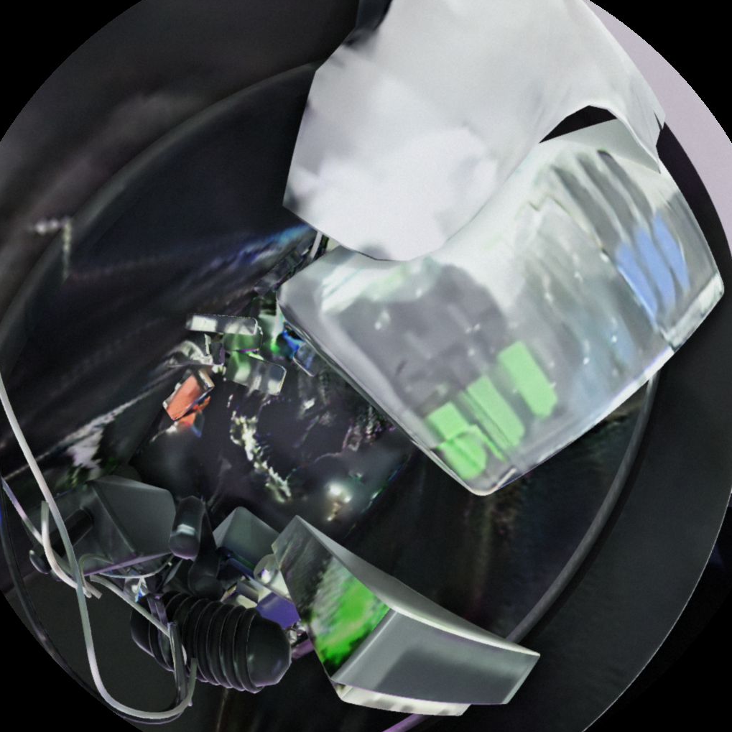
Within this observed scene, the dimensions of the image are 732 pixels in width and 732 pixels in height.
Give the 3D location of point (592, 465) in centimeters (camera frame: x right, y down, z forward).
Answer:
(7.2, 3.2, 7.1)

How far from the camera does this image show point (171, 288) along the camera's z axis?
0.229ft

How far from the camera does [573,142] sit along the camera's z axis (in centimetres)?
6.1

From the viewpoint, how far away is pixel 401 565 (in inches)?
3.97

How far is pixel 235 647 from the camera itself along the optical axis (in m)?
0.039

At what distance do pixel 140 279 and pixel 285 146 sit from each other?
2.03 inches

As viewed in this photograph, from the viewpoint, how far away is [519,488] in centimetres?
8.9

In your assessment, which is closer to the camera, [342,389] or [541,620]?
[541,620]

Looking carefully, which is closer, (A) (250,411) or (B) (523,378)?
(B) (523,378)

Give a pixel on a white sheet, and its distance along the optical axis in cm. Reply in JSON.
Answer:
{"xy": [376, 121], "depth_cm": 4.7}

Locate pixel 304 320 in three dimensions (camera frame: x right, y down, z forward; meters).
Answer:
(-0.017, -0.013, 0.081)

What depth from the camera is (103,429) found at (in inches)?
3.03

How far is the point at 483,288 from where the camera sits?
2.89 inches

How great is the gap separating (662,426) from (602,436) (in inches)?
1.00

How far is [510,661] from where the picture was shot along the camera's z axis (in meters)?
0.030

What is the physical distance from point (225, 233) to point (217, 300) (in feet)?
0.104

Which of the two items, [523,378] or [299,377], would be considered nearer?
[523,378]

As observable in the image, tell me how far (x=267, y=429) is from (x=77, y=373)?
0.076 metres

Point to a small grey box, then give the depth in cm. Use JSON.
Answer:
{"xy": [317, 591], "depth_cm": 4.1}
